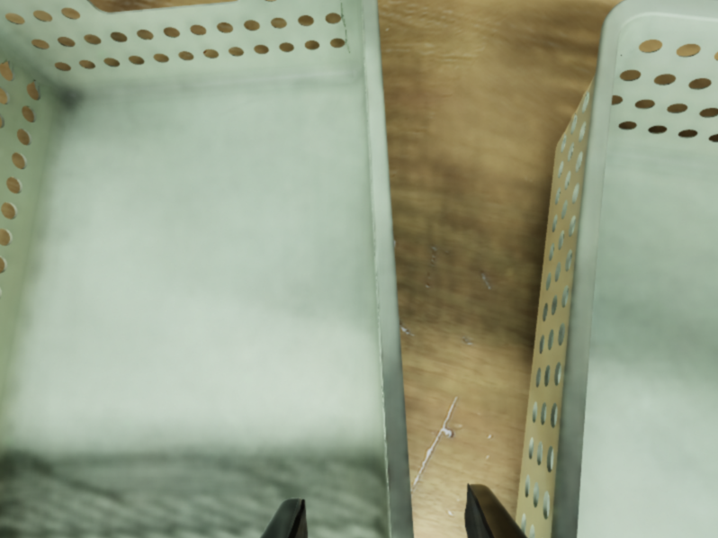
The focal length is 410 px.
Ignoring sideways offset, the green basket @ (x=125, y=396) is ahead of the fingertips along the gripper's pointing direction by eleven centimetres.
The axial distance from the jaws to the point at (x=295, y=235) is sixteen centimetres.
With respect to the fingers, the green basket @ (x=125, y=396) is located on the left.
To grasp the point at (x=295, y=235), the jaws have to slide left.
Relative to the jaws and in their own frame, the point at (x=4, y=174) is nineteen centimetres to the left, five centimetres up and sixteen centimetres forward.
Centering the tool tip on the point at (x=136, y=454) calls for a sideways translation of twelve centimetres to the left.
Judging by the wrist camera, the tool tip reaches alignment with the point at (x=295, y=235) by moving up.
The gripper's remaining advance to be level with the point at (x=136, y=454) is nine centimetres.
